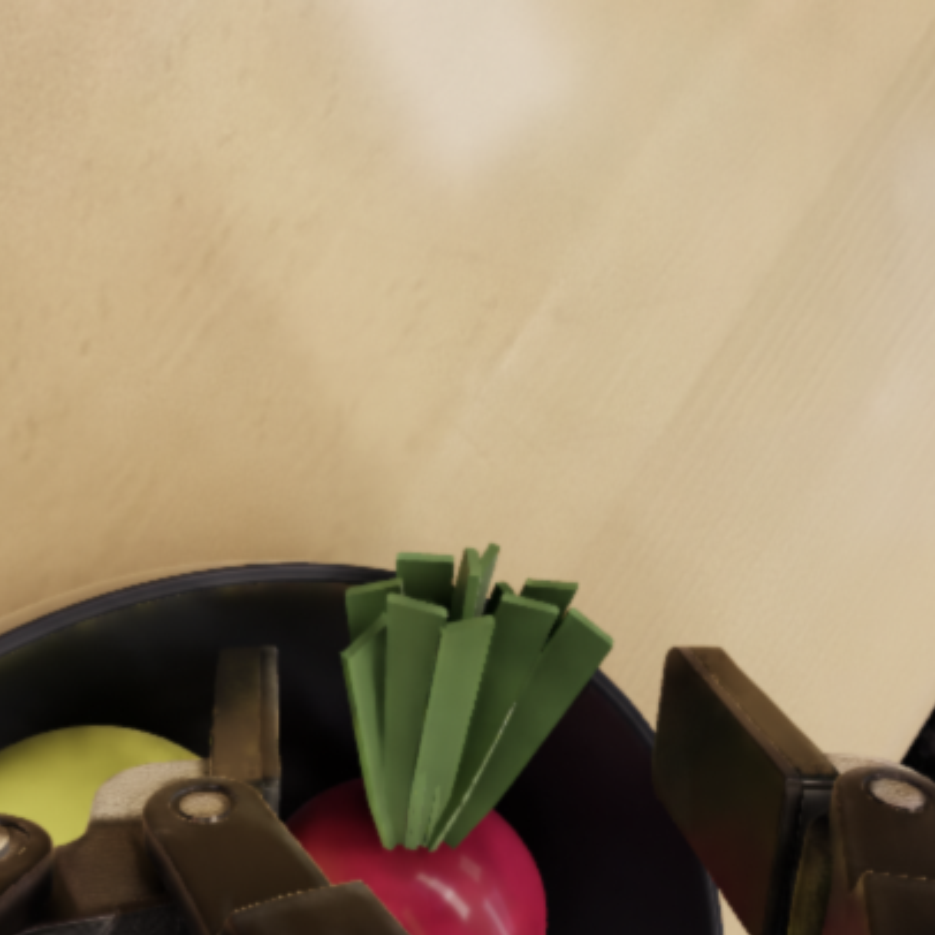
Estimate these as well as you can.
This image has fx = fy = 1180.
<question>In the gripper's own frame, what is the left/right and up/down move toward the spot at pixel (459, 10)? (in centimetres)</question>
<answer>right by 1.4 / up by 9.7</answer>
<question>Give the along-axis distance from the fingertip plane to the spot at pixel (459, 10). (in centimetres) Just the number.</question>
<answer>9.1</answer>
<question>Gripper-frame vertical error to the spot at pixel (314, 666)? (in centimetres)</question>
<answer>down by 1.8</answer>
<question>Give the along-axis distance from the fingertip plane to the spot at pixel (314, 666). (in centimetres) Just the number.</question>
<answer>5.5</answer>
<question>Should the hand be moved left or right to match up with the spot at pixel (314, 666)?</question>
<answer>left</answer>
